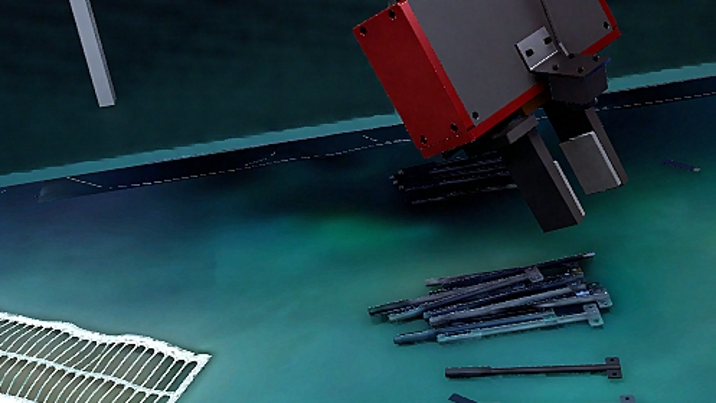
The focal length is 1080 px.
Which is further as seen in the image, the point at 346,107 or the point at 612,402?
the point at 346,107

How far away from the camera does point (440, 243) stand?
697 millimetres

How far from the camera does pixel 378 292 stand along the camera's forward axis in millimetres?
661

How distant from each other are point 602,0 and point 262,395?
30.8 cm

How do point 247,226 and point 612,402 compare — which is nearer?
point 612,402

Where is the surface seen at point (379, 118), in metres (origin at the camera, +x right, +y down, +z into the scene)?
(0.051, -0.195, 2.531)

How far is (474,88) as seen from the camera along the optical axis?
0.575 meters

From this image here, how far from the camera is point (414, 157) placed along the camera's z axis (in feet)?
2.620

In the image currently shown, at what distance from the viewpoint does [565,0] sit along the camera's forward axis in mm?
629

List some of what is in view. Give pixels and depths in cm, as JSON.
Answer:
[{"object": "white basket", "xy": [128, 338], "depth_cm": 64.5}, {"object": "dark rod", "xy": [473, 372], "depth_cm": 58.1}]

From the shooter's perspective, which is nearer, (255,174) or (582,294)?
(582,294)

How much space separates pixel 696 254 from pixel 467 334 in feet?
0.512

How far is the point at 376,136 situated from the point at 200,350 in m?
0.266

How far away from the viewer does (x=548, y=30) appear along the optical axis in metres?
0.616

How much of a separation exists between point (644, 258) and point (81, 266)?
0.370 m

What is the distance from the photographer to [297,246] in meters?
0.716

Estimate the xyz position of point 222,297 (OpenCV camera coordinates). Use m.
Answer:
(-0.085, 0.060, 0.678)

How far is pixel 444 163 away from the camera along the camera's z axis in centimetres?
77.8
